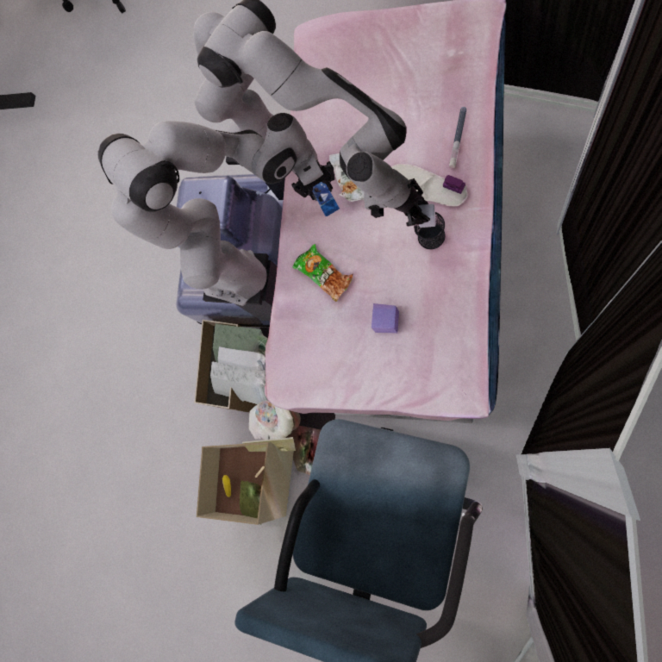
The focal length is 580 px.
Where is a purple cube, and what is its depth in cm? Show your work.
Pixel: (390, 314)
Edge pixels: (384, 332), (386, 304)
Size in pixels = sqrt((386 - 384)^2 + (332 - 304)^2) = 28 px
Real size: about 8.7 cm
Depth = focal length * real size / size in pixels = 580 * 8.7 / 28 = 180.2 cm
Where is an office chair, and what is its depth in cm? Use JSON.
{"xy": [402, 501], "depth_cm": 195.4}
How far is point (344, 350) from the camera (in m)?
1.81
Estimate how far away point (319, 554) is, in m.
1.98
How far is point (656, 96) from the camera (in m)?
1.16
